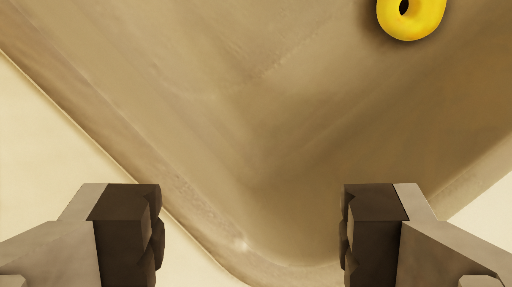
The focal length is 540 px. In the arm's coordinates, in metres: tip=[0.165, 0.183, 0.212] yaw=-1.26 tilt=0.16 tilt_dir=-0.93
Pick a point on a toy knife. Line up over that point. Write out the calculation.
Toy knife: at (433, 0)
Where the gripper would land: (218, 83)
Gap right in the picture ≈ 0.085 m
Gap up in the picture ≈ 0.033 m
Picture right, in the arm's axes = (cos(yaw), sin(yaw)) = (cos(-1.26), sin(-1.26)) = (0.306, -0.952)
Picture up, in the arm's axes = (-sin(yaw), cos(yaw)) = (0.952, 0.306)
Move = gap right × picture right + gap up × picture up = 0.085 × (0.306, -0.952) + 0.033 × (0.952, 0.306) = (0.057, -0.071) m
Target = tip + move = (0.165, 0.183) + (0.057, -0.071) = (0.222, 0.112) m
Length of the move = √(0.057² + (-0.071)²) = 0.091 m
Lined up already (within 0.02 m)? 0.091 ≥ 0.02, so no
